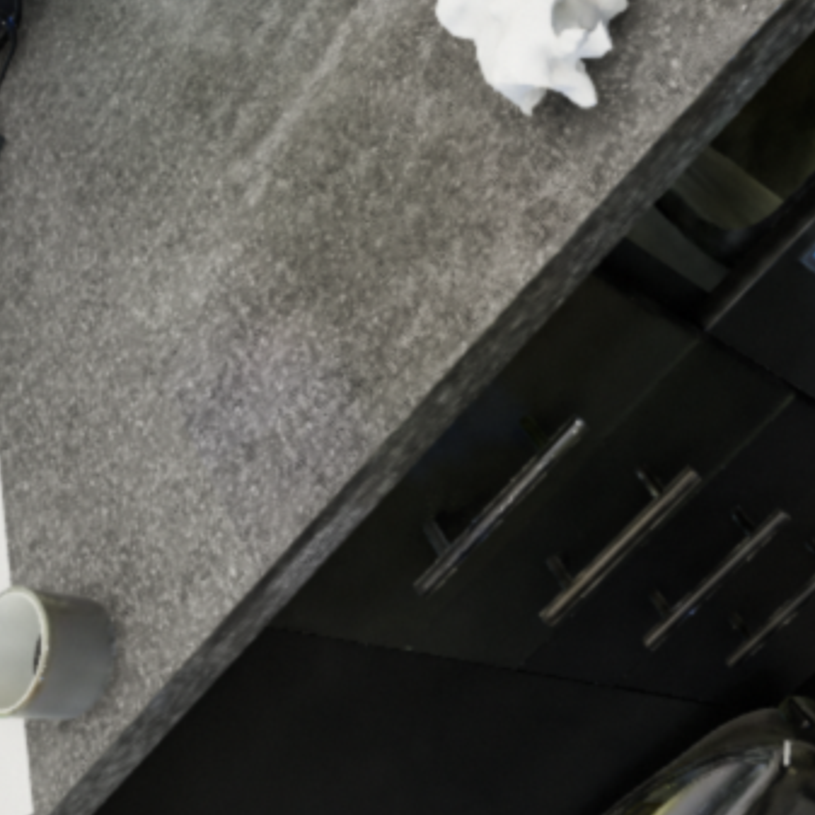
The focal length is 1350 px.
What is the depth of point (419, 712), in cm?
102.7
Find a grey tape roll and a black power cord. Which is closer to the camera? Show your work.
Grey tape roll: at (88, 668), depth ≈ 83.4 cm
Black power cord: at (1, 73), depth ≈ 113.2 cm
Depths: 83.4 < 113.2
Answer: grey tape roll
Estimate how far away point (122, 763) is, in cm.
85.4
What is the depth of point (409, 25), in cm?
83.7
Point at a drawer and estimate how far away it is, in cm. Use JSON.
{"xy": [690, 412], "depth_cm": 91.9}
